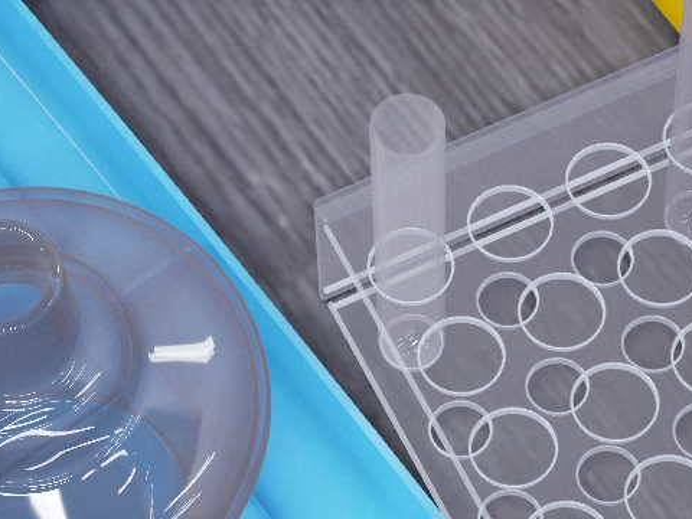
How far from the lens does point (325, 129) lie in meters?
0.678

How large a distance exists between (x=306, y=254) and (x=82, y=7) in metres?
0.067

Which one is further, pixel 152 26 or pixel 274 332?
pixel 152 26

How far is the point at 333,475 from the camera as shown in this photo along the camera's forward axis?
2.104ft

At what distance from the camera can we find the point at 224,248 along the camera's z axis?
2.112 ft

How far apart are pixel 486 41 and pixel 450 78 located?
0.41 inches

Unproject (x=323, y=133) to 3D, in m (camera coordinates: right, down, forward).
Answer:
(-0.004, -0.023, 0.677)

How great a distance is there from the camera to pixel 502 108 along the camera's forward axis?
0.679 meters

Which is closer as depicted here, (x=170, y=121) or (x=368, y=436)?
(x=368, y=436)

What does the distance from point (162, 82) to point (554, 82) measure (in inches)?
2.82

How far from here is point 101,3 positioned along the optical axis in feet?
2.270

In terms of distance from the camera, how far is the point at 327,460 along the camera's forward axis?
2.108 ft

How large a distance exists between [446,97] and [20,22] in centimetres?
7.8

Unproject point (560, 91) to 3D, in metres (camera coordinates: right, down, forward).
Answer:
(0.039, -0.031, 0.680)

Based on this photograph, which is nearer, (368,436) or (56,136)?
(368,436)

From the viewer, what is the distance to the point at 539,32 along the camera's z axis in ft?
2.253

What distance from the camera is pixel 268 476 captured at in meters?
0.642
